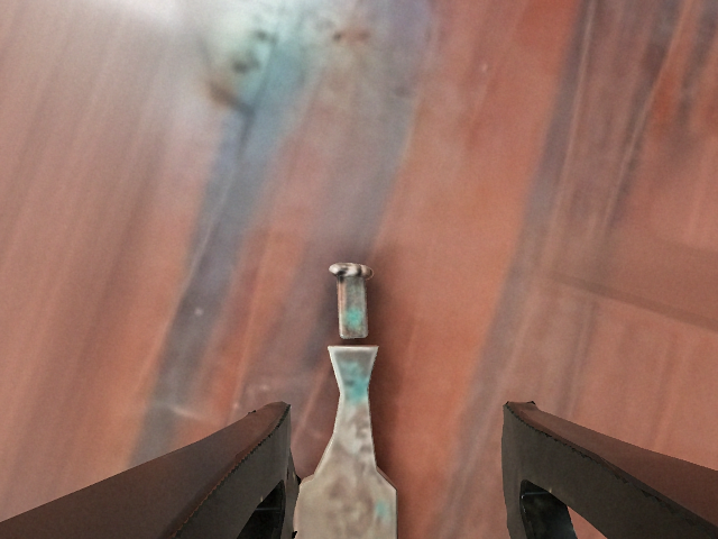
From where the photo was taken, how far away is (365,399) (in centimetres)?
14.5

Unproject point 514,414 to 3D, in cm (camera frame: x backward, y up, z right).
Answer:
(-8.8, -2.3, 2.4)

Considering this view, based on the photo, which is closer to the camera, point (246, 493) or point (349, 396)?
point (246, 493)

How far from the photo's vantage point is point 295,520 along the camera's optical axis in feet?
0.482

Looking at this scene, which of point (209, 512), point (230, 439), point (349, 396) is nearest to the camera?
point (209, 512)

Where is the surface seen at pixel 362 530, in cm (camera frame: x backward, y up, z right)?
(-14.3, -6.6, 0.1)

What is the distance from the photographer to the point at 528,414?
8.5cm

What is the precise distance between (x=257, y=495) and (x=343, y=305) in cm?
8.0

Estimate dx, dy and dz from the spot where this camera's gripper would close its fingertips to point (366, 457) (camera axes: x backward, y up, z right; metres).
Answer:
(-0.049, -0.020, -0.004)

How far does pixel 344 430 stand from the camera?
0.472 ft

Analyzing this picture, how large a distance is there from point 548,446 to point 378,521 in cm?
8.6

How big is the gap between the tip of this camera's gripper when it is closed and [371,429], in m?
0.051

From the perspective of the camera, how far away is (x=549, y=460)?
7.3cm

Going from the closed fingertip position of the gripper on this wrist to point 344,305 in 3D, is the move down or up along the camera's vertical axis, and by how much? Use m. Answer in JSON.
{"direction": "up", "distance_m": 0.019}

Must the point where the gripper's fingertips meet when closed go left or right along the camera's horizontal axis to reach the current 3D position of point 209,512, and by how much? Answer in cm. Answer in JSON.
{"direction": "left", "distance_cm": 1.9}

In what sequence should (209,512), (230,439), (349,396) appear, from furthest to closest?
(349,396) > (230,439) > (209,512)

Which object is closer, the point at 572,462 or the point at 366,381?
the point at 572,462

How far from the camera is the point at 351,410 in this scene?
0.145 metres

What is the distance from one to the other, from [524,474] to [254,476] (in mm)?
40

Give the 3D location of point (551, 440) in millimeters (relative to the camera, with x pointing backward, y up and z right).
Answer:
(-72, -22, 25)

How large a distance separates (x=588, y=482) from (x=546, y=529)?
24mm

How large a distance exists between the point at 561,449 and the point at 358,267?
83 mm

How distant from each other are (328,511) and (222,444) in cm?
9.0

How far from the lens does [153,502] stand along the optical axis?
0.153 feet

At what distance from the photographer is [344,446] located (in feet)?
0.473

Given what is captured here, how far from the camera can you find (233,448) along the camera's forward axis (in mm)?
64
